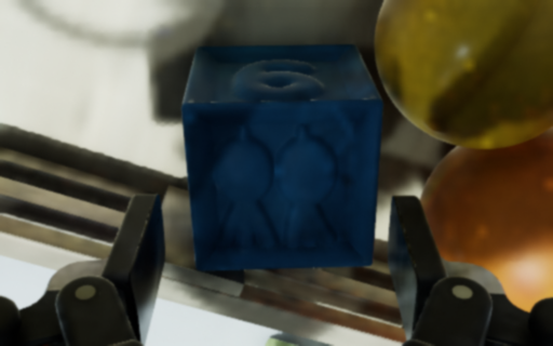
the blue toy block at (267,132) distance from viewpoint = 0.18 m
camera range to the point at (404,294) = 0.15 m
the point at (210,203) camera depth = 0.19 m
lens-to-point at (459,45) distance = 0.17 m
the point at (244,264) depth estimate = 0.20 m
the point at (315,41) z-depth = 0.22 m
range to the point at (310,62) = 0.21 m
